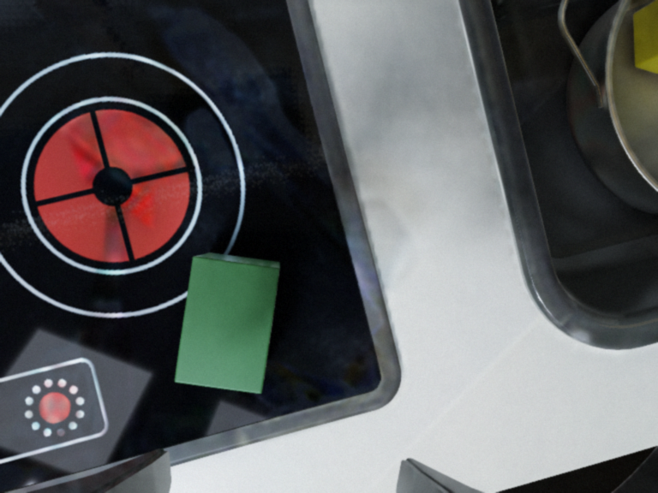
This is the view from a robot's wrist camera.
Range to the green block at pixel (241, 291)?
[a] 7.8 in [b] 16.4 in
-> [a] 7.8 in
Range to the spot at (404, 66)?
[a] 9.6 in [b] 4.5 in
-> [a] 9.6 in
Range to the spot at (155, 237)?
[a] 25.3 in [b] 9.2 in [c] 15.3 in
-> [b] 9.2 in
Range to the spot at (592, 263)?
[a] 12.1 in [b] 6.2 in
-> [a] 12.1 in
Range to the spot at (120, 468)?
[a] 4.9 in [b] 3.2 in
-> [a] 4.9 in
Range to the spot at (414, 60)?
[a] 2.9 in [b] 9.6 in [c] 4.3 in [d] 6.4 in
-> [b] 9.6 in
